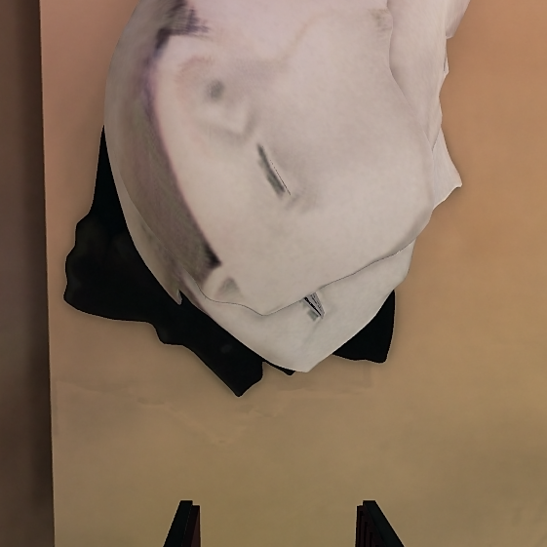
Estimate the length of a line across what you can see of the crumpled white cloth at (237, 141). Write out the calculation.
Physical size ≈ 16.8 cm
Edge pixels: (120, 176), (402, 94)
Apparent size = √((402 - 120)² + (176 - 94)²) = 294 px
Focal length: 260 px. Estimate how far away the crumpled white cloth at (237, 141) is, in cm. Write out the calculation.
Distance = focal length × physical size / apparent size = 260 × 16.8 / 294 = 14.9 cm
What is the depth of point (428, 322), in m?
0.262
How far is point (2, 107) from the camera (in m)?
0.341
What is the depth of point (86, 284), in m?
0.250
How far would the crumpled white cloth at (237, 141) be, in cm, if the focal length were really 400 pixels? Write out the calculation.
Distance = focal length × physical size / apparent size = 400 × 16.8 / 294 = 22.9 cm
